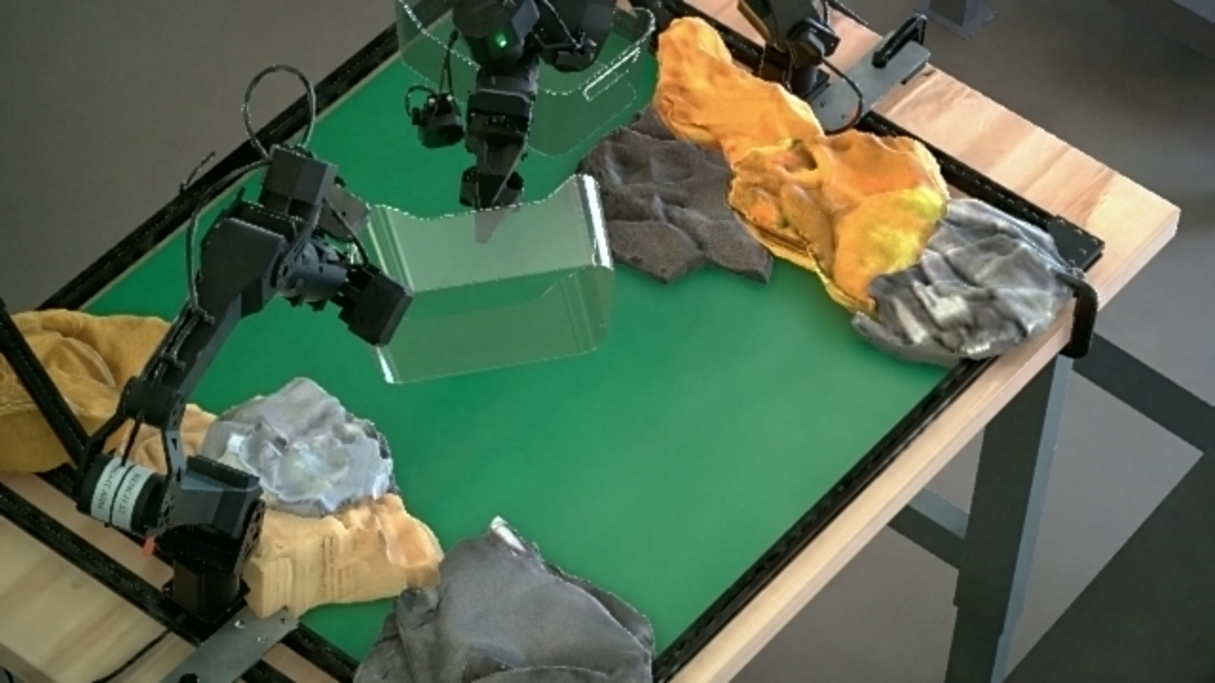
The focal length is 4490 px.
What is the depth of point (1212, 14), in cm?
573.8
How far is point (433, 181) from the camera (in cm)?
462.5
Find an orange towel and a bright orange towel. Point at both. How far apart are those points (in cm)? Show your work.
Orange towel: at (887, 186), depth ≈ 458.0 cm
Bright orange towel: at (747, 110), depth ≈ 461.1 cm
Gap across the image ≈ 16.3 cm
Depth gap = 461.1 − 458.0 = 3.1 cm
Straight-line distance = √(gap across the image² + depth gap²) = √(16.3² + 3.1²) = 16.6 cm
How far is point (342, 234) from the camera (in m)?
4.094
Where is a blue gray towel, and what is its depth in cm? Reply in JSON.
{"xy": [295, 456], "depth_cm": 426.4}
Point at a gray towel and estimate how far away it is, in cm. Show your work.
Pixel: (965, 298)
Edge pixels: (922, 255), (1018, 347)
Size in pixels = √((1018 − 922)² + (347 − 255)²) = 133 px
Actual size ≈ 13.4 cm
Distance from the camera = focal length × actual size ÷ size in pixels = 4490 × 13.4 ÷ 133 = 452.4 cm
